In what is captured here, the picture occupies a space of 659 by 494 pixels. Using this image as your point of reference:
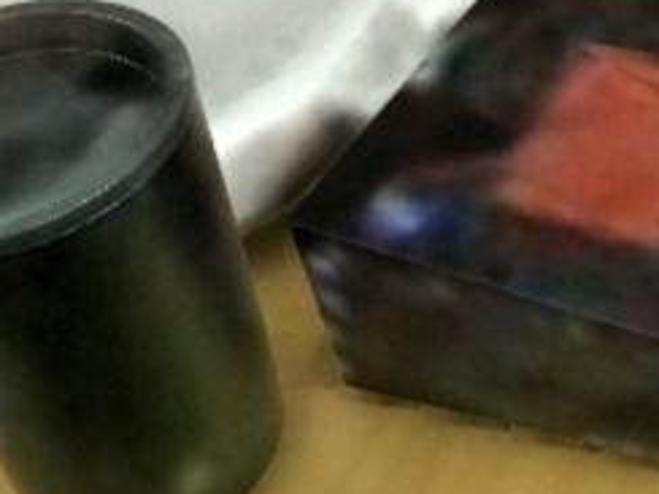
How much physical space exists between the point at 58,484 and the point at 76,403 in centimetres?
3.6

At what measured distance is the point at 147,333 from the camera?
0.323 m

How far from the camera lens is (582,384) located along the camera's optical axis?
1.165 feet

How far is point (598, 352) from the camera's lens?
343 mm

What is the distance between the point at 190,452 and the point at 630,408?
105 mm

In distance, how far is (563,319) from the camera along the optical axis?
34.1 cm

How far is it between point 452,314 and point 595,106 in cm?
6.6

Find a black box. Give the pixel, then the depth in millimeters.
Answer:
[495, 255], 350 millimeters

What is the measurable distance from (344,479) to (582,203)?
9.4 cm

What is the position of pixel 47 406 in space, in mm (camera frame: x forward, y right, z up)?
(330, -63, -35)

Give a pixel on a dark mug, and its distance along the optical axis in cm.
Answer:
(112, 265), 30.5 cm

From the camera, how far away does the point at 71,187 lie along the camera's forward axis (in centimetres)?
30.9

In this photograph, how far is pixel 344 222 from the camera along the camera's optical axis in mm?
362

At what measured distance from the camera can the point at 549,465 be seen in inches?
14.77

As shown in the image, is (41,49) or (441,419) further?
(441,419)

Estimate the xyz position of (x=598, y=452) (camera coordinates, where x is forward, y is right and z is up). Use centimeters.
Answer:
(37.5, 6.7, -5.1)

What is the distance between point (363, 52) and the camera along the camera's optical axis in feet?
1.387
